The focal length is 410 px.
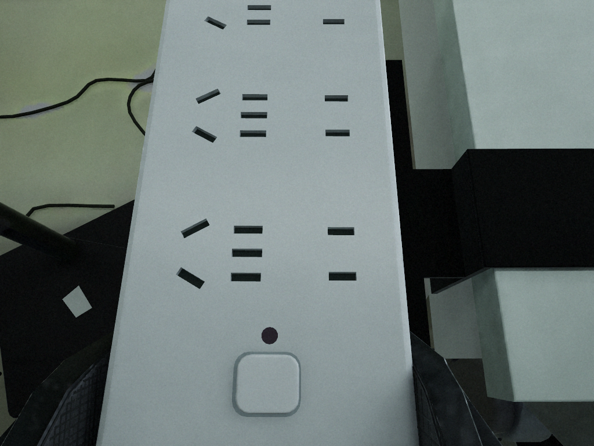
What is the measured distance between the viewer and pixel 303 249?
101 millimetres

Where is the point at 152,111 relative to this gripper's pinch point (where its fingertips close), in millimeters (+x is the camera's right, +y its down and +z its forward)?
(-32, -57, 3)

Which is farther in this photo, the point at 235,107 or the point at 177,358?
the point at 235,107

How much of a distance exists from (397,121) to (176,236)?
0.123 metres

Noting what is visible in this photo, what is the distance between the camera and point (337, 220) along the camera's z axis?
0.339ft

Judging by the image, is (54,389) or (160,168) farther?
(160,168)

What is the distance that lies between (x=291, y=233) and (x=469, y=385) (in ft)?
1.415

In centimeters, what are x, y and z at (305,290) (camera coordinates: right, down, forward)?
(0.2, 1.6, 9.7)

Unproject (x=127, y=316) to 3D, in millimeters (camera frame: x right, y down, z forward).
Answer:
(-39, 21, 95)

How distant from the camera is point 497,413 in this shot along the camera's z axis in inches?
15.71

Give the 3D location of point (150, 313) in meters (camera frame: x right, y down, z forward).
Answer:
(-0.034, 0.021, 0.095)

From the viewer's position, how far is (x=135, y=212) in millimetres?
104

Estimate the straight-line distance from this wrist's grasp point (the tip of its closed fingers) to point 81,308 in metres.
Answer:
0.695

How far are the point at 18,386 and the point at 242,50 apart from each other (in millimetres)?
755

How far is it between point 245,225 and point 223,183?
13 millimetres

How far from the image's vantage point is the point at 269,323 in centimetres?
9.4

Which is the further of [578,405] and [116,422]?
[578,405]

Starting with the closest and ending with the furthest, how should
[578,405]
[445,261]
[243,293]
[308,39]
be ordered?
[243,293] < [308,39] < [445,261] < [578,405]

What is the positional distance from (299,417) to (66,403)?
47mm

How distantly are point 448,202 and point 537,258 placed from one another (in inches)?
1.59

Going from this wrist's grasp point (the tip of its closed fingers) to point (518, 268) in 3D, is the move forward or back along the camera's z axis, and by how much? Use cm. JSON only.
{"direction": "forward", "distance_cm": 3.6}

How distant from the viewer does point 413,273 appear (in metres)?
0.164

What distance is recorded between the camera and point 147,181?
0.107m

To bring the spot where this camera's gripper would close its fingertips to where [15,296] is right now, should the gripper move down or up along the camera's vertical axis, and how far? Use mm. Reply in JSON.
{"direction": "down", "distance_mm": 99}

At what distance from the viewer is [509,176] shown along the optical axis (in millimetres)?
157

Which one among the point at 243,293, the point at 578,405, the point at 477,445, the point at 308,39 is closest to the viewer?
the point at 477,445

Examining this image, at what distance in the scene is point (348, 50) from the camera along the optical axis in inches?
4.82
